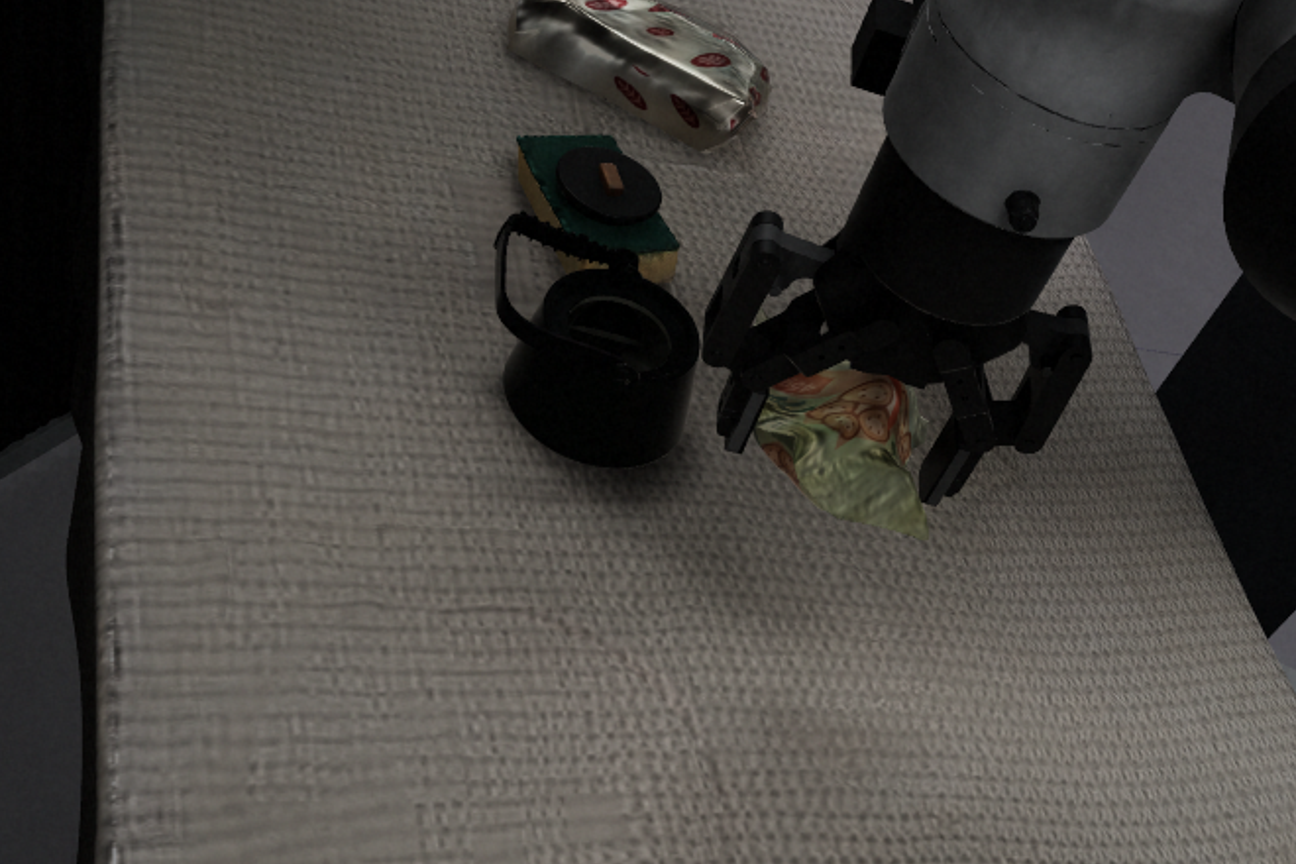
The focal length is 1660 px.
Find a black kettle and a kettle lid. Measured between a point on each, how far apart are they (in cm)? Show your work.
Black kettle: pixel (595, 387), depth ≈ 78.3 cm
Kettle lid: pixel (580, 171), depth ≈ 89.4 cm
Gap across the image ≈ 13.3 cm
Depth gap = 89.4 − 78.3 = 11.1 cm
Straight-line distance = √(gap across the image² + depth gap²) = √(13.3² + 11.1²) = 17.3 cm
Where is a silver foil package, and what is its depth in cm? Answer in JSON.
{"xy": [601, 18], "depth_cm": 99.1}
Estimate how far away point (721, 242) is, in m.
0.961
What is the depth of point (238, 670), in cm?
67.6
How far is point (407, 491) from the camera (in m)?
0.766
